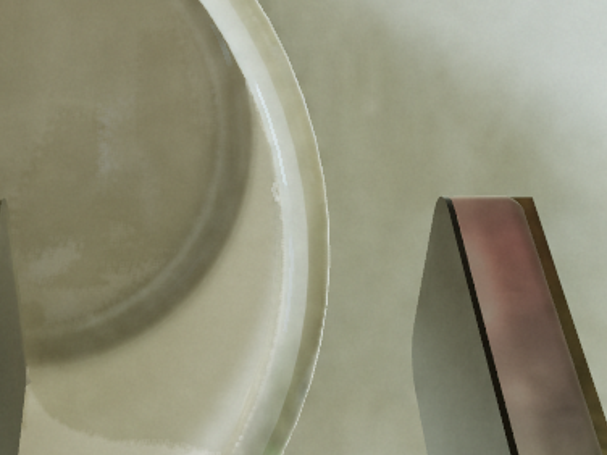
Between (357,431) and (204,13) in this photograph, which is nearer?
(204,13)

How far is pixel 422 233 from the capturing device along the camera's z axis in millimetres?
214

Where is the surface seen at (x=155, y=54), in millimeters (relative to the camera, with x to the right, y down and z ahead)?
(-23, -27, 200)

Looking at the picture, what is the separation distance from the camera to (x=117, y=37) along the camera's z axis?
0.653 feet

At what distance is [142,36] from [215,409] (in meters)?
0.080

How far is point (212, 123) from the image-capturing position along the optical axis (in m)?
0.202

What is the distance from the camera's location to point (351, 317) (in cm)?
21.8

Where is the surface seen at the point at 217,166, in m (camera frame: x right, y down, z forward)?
(-0.013, -0.009, 0.203)

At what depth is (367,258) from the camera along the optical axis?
0.710ft

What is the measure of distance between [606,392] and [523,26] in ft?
0.186

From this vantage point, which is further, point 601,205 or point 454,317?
point 601,205

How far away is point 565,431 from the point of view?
8.8 centimetres

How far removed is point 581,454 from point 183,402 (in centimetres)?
7.4

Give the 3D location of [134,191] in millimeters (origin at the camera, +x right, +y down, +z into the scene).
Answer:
(-26, -6, 204)

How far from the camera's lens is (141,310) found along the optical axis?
0.206 m

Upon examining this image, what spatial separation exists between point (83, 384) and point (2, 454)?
0.295 feet

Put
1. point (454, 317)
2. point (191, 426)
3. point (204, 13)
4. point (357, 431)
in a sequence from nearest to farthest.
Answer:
point (454, 317), point (191, 426), point (204, 13), point (357, 431)

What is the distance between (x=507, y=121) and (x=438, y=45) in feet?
0.052

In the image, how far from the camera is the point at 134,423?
16.2cm

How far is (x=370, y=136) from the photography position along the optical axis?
213 millimetres

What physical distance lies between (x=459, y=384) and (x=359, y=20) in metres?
0.117

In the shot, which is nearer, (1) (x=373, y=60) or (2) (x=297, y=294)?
(2) (x=297, y=294)

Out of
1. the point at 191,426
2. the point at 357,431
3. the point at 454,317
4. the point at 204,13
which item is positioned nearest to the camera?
the point at 454,317
